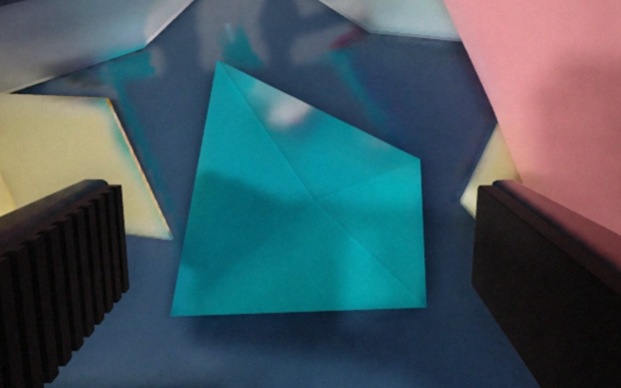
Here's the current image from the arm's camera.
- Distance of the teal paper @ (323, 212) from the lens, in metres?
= 0.129
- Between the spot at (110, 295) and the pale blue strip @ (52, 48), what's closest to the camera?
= spot at (110, 295)
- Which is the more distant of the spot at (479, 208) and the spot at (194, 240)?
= spot at (194, 240)
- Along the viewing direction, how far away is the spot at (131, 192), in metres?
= 0.136
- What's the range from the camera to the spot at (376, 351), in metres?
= 0.130
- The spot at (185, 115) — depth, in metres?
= 0.142
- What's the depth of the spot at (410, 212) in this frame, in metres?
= 0.134
